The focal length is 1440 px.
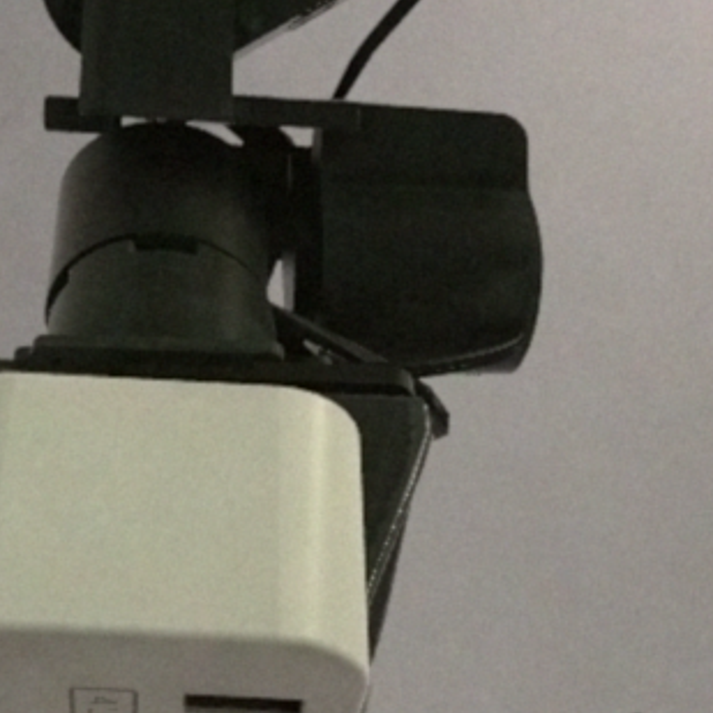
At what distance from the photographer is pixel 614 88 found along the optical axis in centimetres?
67.6

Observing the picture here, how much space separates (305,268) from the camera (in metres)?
0.365

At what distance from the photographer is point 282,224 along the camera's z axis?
404 millimetres

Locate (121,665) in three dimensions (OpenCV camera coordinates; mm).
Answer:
(-24, 31, 144)

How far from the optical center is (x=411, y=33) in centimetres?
66.9

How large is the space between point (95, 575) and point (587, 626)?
1.807 feet

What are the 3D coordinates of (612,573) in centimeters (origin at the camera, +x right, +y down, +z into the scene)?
(11.4, 9.7, 67.0)

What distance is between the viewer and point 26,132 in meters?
0.651

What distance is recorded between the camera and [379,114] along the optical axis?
1.185 ft

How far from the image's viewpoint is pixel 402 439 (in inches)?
10.63

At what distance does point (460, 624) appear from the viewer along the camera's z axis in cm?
66.3

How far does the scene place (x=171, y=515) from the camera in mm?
147

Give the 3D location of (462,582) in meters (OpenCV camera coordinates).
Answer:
(0.047, 0.102, 0.663)
